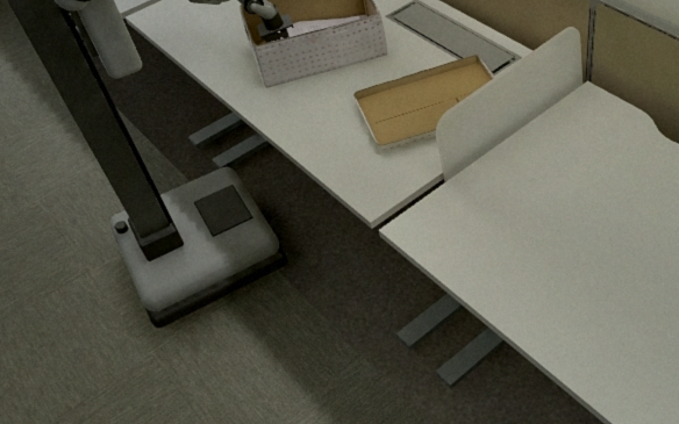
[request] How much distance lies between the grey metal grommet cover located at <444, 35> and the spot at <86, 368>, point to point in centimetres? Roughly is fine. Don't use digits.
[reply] One hundred sixty-one centimetres.
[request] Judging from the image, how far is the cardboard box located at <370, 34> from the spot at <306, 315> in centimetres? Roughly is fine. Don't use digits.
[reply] Ninety-nine centimetres.
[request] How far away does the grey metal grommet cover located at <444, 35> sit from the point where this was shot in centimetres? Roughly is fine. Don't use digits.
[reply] Two hundred forty-five centimetres.
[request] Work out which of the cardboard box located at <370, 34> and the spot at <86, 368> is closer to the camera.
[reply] The cardboard box located at <370, 34>.
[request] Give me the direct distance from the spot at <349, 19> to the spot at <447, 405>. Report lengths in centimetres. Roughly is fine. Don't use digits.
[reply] One hundred twenty-eight centimetres.
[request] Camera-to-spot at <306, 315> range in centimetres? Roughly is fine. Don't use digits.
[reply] Two hundred seventy-three centimetres.
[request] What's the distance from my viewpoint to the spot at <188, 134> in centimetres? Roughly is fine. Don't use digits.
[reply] Three hundred fifty-one centimetres.
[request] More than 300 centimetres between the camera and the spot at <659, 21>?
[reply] No.
